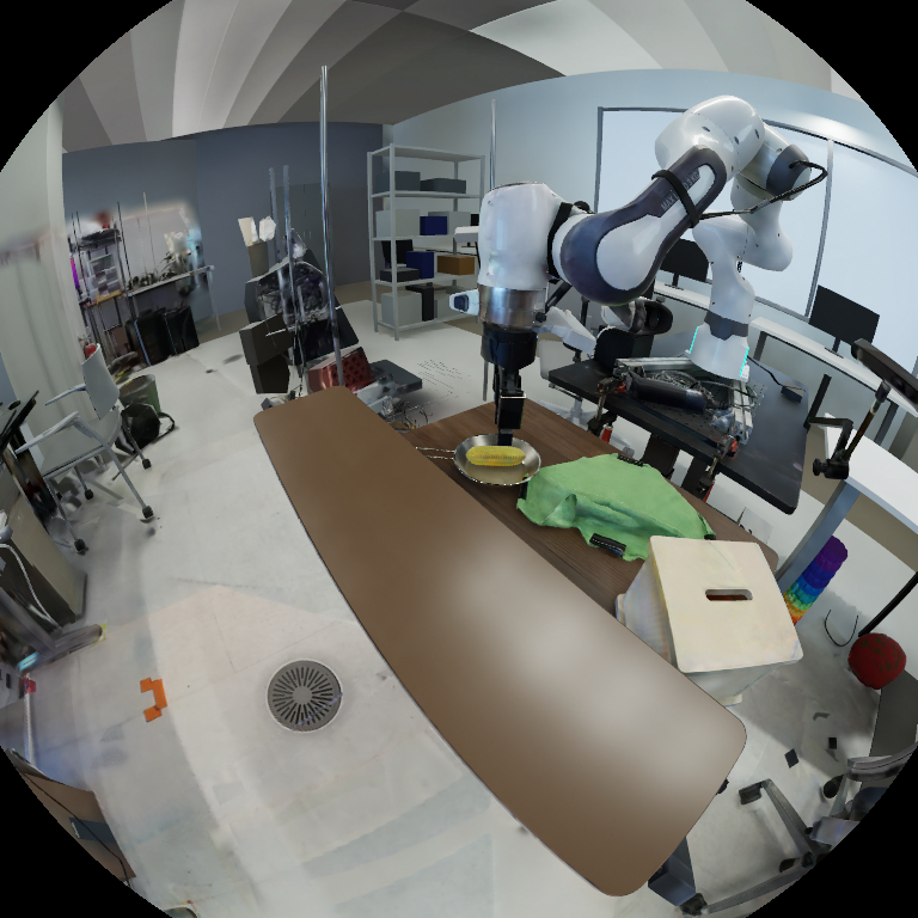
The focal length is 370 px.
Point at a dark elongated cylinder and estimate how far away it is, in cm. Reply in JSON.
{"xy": [658, 387], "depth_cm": 66.9}
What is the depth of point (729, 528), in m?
0.482
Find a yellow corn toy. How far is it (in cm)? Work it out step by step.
Position in the image: (488, 454)
Edges: (466, 456), (525, 456)
Size in pixels = 525 - 466 = 59 px
Real size ≈ 9.4 cm
Distance from the camera = focal length · real size / size in pixels = 370 · 9.4 / 59 = 58.9 cm
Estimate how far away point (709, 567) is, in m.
0.296
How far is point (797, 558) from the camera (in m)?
0.804
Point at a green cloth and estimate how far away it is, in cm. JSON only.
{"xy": [612, 507], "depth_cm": 48.1}
